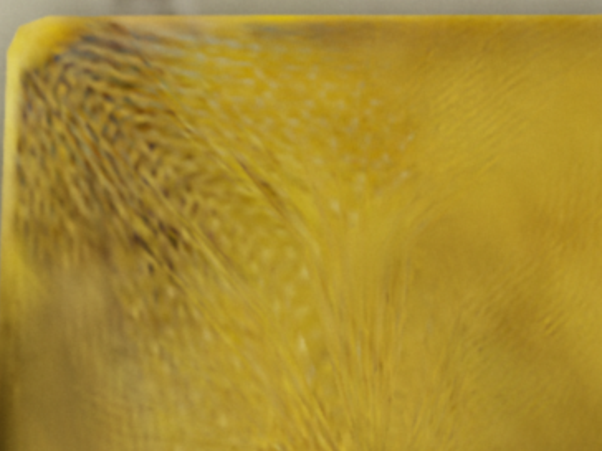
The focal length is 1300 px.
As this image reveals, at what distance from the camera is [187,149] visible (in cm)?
13.3

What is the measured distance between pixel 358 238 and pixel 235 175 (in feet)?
0.046

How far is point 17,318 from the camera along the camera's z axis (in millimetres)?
126

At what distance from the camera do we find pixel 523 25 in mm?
140

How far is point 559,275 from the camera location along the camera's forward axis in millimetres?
132

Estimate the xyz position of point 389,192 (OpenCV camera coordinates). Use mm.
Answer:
(9, -3, 133)

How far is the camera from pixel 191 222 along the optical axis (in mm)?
130

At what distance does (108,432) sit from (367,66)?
4.6 cm

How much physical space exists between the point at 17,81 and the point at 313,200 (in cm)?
3.3

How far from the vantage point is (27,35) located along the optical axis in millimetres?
135

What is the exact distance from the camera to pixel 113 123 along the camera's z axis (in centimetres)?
13.3

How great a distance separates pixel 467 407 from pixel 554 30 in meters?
0.042

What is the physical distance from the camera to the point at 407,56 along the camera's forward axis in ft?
0.451

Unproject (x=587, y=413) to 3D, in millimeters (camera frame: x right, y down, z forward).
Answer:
(28, 18, 128)

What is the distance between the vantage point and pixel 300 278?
0.130 m

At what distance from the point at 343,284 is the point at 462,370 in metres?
0.014

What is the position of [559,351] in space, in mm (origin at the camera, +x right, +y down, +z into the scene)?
(26, 12, 130)
